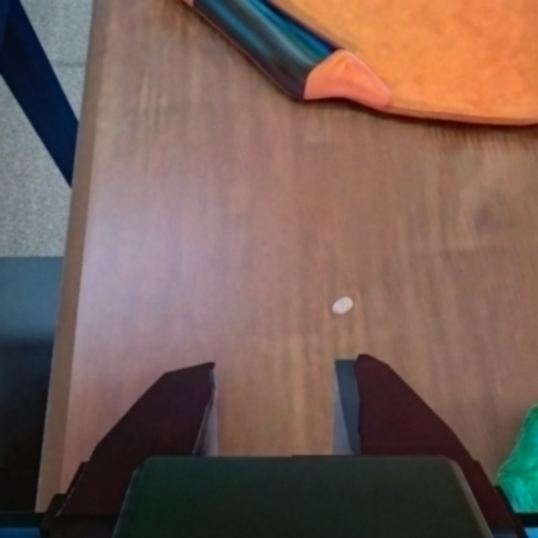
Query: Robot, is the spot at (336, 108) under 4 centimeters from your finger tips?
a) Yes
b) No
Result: b)
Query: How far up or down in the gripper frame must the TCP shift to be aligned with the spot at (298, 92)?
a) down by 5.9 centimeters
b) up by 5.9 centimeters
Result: b)
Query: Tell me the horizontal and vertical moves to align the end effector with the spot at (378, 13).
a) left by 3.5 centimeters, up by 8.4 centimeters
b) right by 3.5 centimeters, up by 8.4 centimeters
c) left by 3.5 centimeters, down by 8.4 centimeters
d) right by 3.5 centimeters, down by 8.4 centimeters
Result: b)
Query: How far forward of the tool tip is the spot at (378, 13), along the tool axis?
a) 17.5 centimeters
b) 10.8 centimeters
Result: b)
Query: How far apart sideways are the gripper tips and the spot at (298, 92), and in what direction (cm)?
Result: Right by 0.7 centimeters.
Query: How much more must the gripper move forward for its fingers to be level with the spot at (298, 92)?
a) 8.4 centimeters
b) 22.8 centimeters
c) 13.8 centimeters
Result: a)
